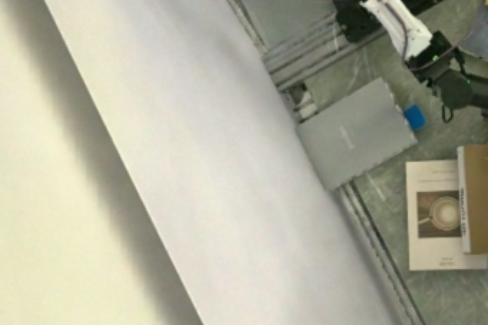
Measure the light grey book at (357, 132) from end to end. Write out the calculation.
True size ≈ 22.3 cm
Opposite edges: (309, 160), (400, 108)
Apparent size = √((400 - 309)² + (160 - 108)²) = 105 px
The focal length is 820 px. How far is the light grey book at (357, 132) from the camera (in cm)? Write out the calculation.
Distance from the camera = focal length × true size / apparent size = 820 × 22.3 / 105 = 174.2 cm
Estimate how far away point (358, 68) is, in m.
1.741
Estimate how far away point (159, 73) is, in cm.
116.6
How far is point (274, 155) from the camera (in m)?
1.506
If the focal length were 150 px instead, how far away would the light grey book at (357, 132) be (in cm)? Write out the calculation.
Distance from the camera = focal length × true size / apparent size = 150 × 22.3 / 105 = 31.9 cm
